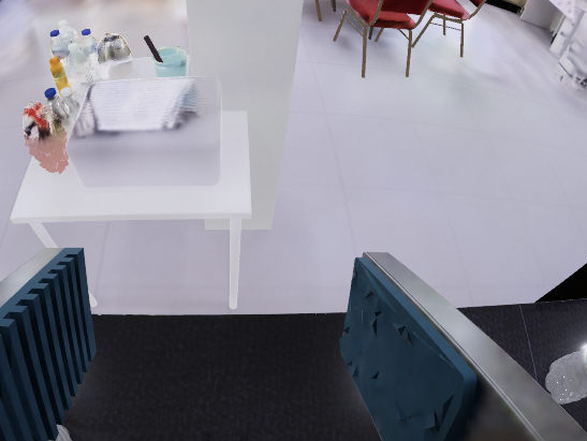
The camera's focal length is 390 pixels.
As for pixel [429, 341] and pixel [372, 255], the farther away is pixel [372, 255].
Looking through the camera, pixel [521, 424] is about 1.2 inches away.
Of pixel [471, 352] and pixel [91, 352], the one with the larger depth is pixel [91, 352].
